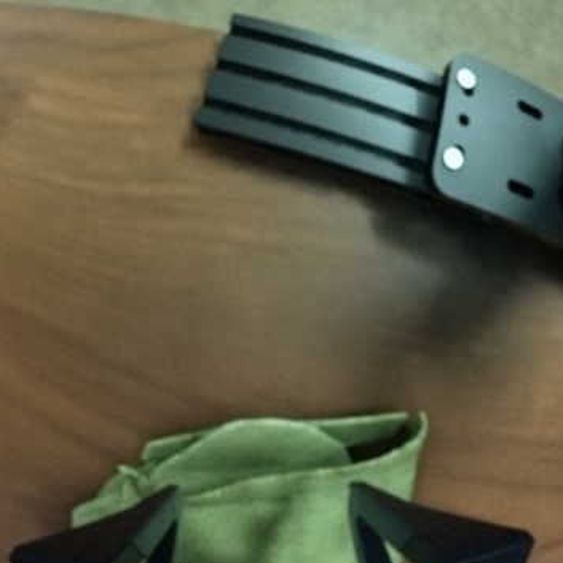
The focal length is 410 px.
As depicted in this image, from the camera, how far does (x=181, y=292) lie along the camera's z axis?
0.624ft

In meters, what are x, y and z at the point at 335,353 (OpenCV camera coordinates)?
(0.026, 0.035, 0.196)

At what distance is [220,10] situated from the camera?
2.909ft

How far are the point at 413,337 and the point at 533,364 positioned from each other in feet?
0.268

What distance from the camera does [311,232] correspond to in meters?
0.192

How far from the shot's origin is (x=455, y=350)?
0.658ft

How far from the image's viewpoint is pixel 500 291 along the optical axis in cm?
20.1

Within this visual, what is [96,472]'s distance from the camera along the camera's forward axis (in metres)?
0.193

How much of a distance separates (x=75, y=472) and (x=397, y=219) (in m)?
0.217

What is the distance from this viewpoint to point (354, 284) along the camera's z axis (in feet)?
0.640

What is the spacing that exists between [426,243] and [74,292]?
6.96 inches

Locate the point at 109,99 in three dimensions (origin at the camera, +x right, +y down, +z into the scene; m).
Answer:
(-0.088, -0.091, 0.182)

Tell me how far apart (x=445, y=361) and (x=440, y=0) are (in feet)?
3.813

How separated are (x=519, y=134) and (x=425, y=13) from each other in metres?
1.055

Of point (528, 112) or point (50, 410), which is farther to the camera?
point (50, 410)

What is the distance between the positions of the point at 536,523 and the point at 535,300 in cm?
16.1

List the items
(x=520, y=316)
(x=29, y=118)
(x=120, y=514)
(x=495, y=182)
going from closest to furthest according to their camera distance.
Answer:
(x=120, y=514) → (x=495, y=182) → (x=29, y=118) → (x=520, y=316)

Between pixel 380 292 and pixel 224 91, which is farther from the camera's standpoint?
pixel 380 292

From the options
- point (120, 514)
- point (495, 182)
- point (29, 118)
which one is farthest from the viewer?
point (29, 118)

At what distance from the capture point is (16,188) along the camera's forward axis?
18.1 centimetres

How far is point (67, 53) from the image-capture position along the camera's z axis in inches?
7.03

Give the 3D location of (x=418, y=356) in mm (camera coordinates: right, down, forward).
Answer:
(69, 39, 199)

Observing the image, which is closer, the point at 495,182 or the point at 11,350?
the point at 495,182
